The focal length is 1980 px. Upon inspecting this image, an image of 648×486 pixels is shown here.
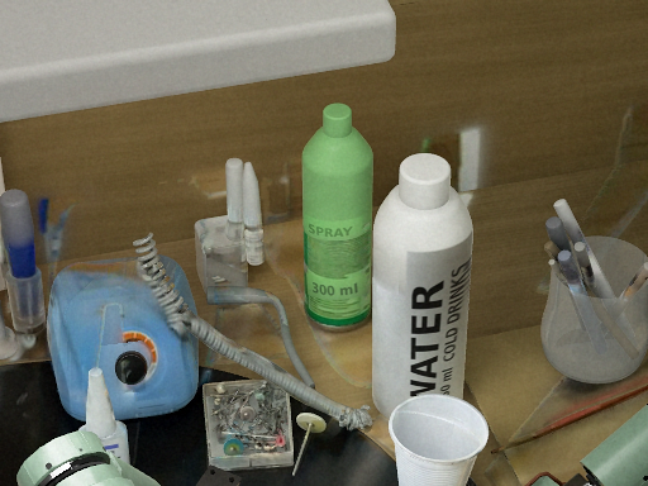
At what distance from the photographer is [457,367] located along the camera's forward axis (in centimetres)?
163.1

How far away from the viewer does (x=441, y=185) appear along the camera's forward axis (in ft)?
4.99

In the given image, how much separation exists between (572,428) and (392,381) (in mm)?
157

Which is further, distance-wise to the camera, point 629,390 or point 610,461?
point 629,390

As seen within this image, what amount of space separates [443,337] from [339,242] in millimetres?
149

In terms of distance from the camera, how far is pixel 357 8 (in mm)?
979

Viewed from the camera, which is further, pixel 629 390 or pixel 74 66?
pixel 629 390

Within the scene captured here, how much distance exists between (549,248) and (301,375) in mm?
238

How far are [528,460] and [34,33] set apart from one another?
779 mm

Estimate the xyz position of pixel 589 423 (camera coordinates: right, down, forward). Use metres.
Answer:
(0.222, 0.151, 1.654)

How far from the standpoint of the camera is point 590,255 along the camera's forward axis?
5.517 feet

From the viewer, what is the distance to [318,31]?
96.9 centimetres

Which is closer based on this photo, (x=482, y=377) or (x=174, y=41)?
(x=174, y=41)

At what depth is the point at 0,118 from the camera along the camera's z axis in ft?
3.12

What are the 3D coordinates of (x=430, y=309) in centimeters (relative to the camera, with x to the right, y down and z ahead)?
(8.5, 5.3, 157.1)

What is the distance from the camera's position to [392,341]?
1.60 meters

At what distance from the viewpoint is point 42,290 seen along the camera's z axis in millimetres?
1734
